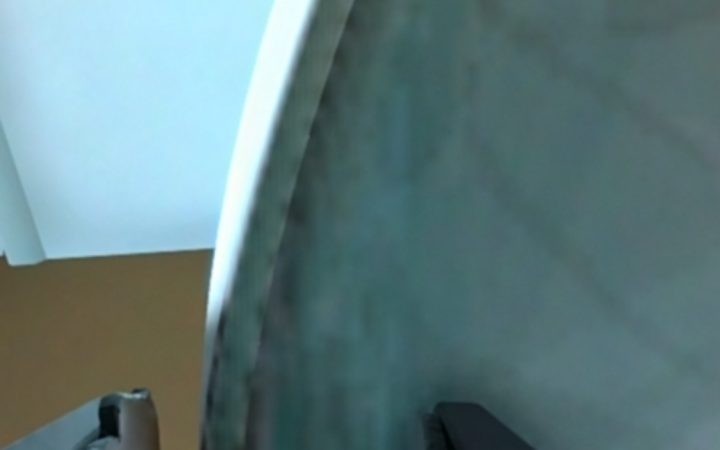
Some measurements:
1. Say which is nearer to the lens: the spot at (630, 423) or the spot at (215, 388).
The spot at (215, 388) is closer to the camera.
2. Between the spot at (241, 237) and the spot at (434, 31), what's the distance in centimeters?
Best guess: 2.8 centimetres.
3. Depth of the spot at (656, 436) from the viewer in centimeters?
Estimated at 11.2 centimetres.
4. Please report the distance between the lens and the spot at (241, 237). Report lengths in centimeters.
6.7 centimetres.
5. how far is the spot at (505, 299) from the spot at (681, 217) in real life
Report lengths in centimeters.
It comes to 1.5 centimetres.
